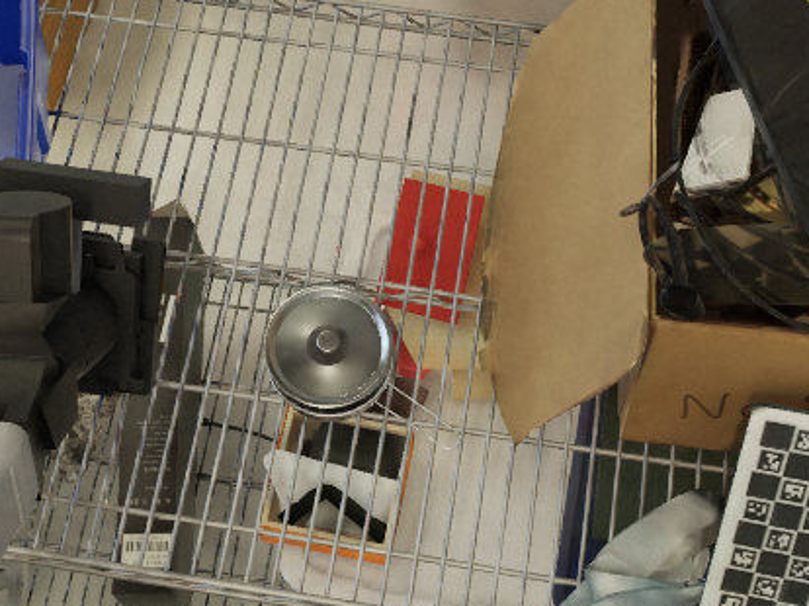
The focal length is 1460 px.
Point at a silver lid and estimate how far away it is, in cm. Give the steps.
Location: (311, 360)
Edges: (263, 346), (392, 346)
Size in pixels = 392 - 263 = 129 px
Actual size ≈ 9.8 cm
Depth = focal length · actual size / size in pixels = 1460 · 9.8 / 129 = 110.9 cm
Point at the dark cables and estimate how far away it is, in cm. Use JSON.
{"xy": [702, 266], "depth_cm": 94.0}
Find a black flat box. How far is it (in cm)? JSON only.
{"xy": [794, 16], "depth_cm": 98.6}
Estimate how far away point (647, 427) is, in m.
1.085
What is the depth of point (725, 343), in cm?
95.2
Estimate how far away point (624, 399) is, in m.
1.089
